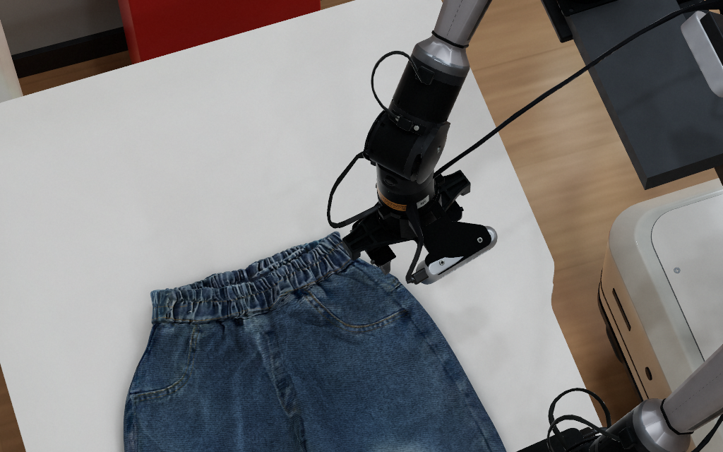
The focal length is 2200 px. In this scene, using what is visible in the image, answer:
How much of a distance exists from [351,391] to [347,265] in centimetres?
14.6

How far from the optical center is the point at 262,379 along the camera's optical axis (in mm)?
2340

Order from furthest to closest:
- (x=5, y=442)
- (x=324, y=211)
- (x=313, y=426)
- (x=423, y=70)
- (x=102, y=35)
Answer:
(x=102, y=35)
(x=5, y=442)
(x=324, y=211)
(x=313, y=426)
(x=423, y=70)

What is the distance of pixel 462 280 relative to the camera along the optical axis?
2412 millimetres

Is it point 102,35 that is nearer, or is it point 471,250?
point 471,250

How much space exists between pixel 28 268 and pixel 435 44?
1.980 feet

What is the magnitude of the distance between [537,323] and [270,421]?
31.1 cm

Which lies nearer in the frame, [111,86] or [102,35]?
[111,86]

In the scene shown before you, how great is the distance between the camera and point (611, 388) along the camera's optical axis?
314.5cm

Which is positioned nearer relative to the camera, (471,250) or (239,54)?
(471,250)

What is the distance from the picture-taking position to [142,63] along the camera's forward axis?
8.355 feet

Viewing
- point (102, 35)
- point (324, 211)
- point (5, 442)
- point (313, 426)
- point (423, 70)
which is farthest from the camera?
point (102, 35)

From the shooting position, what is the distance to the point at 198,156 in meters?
2.49

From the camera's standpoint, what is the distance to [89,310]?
240.3 centimetres

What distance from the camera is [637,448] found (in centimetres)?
188.8

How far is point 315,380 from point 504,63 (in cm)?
116.9

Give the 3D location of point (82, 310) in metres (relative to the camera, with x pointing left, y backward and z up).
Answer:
(0.305, -2.403, -0.092)

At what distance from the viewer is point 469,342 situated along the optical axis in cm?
237.8

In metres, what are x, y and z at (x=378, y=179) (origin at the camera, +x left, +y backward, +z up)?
(-0.017, -2.158, 0.046)

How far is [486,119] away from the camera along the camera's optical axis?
8.217ft

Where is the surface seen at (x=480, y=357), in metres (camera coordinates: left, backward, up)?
(-0.128, -2.369, -0.142)

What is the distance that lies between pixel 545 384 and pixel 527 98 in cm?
108.0

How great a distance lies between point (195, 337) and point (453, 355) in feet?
0.91
